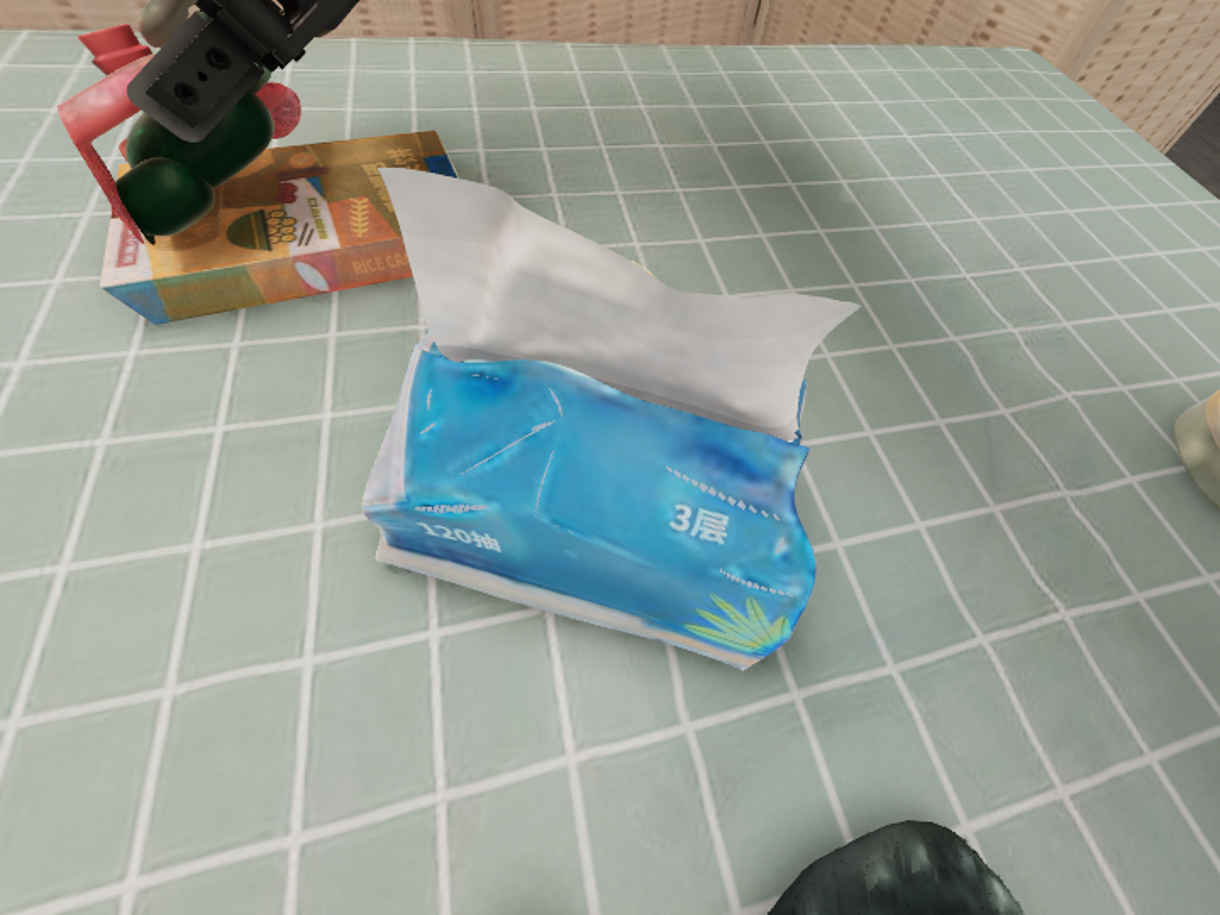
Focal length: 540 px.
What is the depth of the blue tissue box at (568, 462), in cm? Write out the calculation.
Actual size ≈ 12.4 cm
Opposite edges: (395, 411), (806, 534)
Size in pixels = √((806 - 395)² + (534 - 411)²) = 429 px
Distance = focal length · actual size / size in pixels = 540 · 12.4 / 429 = 15.6 cm
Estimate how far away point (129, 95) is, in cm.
18.0
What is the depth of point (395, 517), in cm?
16.2
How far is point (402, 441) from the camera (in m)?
0.16
